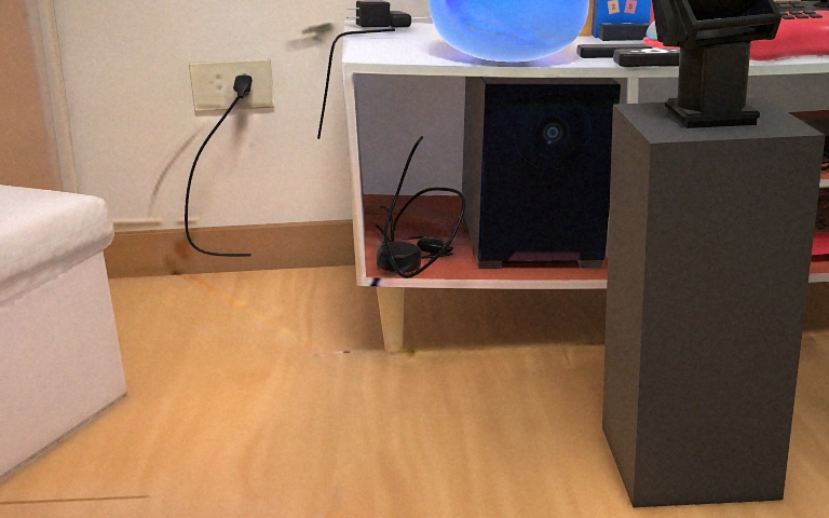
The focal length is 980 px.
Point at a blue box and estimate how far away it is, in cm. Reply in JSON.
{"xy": [605, 10], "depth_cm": 123.1}
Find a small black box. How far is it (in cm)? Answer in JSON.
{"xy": [628, 30], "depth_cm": 122.2}
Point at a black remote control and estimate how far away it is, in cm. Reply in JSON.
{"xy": [661, 57], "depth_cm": 105.5}
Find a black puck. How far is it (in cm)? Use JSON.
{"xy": [398, 254], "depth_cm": 114.4}
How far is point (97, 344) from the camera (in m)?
1.10
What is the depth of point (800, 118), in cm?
137.4
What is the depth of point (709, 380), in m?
0.86
